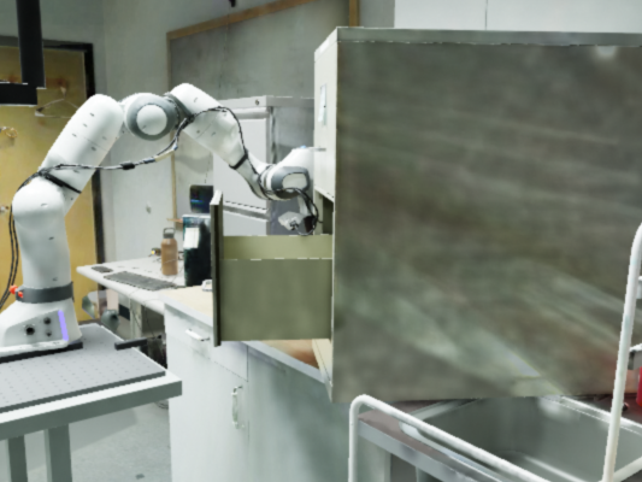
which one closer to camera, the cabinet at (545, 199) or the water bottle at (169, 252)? cabinet
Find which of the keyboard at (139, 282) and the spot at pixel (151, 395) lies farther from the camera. keyboard at (139, 282)
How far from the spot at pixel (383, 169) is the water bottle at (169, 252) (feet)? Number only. 7.4
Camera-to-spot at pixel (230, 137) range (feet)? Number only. 5.3
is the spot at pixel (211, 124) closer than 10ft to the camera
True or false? True
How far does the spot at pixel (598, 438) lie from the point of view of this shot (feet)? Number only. 4.5
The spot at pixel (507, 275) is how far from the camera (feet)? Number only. 4.5
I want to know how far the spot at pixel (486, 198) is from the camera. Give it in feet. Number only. 4.4
